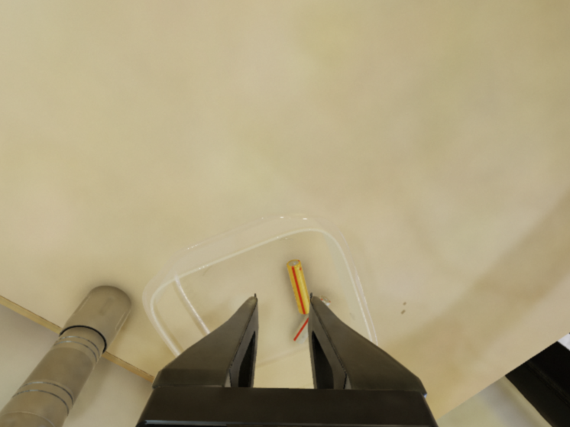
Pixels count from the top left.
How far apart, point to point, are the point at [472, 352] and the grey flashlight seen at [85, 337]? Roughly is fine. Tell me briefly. Straight line: 32cm.
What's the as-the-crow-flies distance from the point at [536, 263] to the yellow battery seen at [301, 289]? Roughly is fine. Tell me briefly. Roughly 20cm in a straight line.
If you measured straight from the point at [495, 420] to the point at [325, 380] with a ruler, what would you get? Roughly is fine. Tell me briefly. Somewhere around 45cm.
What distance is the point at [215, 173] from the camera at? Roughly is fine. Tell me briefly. Its depth is about 19cm.
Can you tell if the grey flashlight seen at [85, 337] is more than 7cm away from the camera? yes
